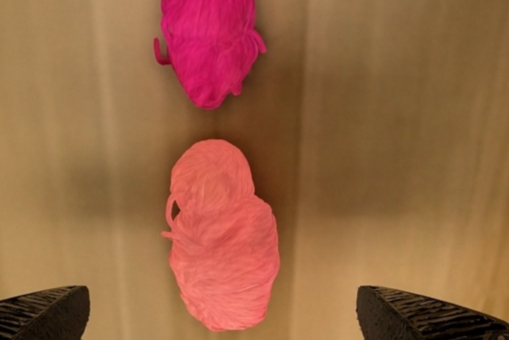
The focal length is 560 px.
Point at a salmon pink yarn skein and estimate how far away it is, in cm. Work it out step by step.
Location: (205, 265)
Endpoints: (194, 144), (247, 327)
Size in the image = sqrt((247 - 194)^2 + (327 - 144)^2) = 191 px
Physical size ≈ 8.5 cm
Distance = focal length * physical size / size in the image = 560 * 8.5 / 191 = 24.9 cm
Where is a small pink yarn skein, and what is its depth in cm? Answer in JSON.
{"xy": [216, 31], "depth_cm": 20.4}
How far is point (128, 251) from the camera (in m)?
0.28
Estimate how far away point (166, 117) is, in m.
0.25
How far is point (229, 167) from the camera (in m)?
0.23
